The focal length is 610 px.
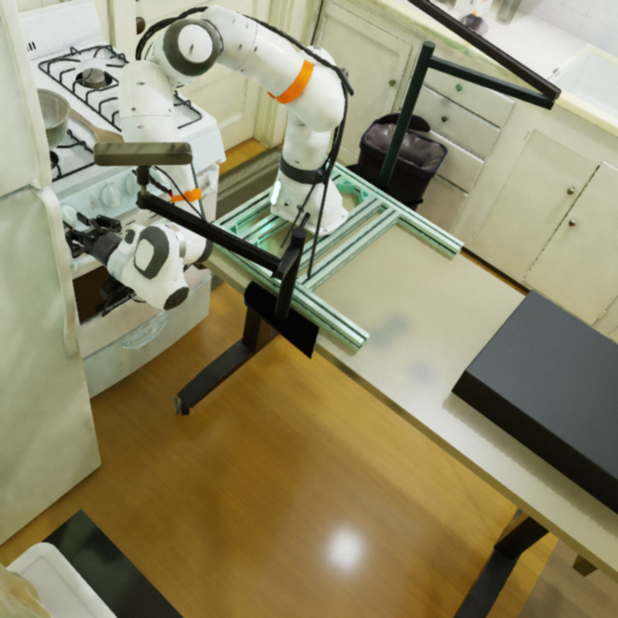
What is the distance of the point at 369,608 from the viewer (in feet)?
6.057

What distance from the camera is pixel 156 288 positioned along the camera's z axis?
1.282 metres

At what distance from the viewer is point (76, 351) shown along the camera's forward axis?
1.459 metres

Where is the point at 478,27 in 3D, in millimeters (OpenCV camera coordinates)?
(672, -1116, 2430)

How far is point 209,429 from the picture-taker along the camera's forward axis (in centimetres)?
212.2

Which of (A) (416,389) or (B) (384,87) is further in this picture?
(B) (384,87)

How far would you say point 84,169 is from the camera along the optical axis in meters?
1.482

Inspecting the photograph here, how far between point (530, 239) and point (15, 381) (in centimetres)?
214.2

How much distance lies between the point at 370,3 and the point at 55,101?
1607mm

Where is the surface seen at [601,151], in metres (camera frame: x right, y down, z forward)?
(1.094, -0.588, 2.290)

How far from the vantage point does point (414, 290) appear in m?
1.598

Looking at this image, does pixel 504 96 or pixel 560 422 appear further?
pixel 504 96

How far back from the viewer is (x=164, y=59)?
1.206 meters

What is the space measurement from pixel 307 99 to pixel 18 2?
975 millimetres

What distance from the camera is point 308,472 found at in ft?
6.852

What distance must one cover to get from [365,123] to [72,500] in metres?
2.053

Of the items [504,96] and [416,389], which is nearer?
[416,389]
